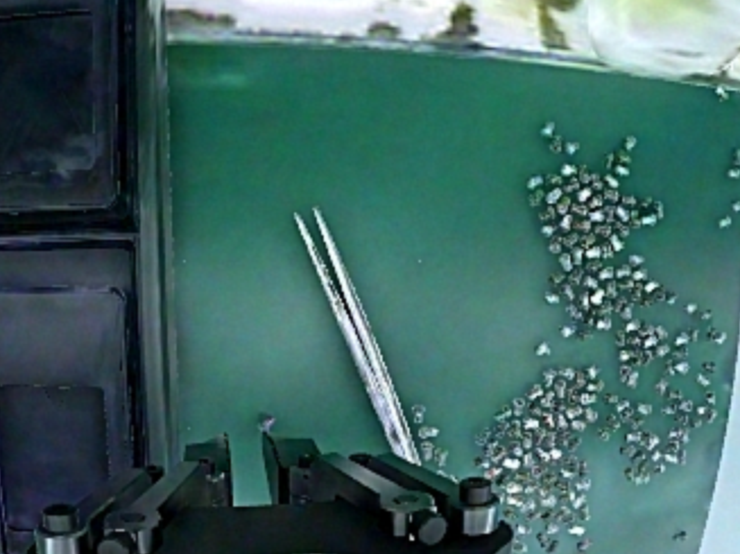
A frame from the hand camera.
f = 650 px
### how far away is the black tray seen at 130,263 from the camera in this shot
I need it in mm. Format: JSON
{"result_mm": 221}

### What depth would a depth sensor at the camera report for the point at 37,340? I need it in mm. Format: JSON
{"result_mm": 209}

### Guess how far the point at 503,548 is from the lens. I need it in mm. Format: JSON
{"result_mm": 115}

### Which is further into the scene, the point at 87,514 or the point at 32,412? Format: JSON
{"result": "point at 32,412"}

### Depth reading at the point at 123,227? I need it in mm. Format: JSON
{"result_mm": 215}

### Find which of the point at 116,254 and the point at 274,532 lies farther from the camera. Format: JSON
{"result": "point at 116,254"}

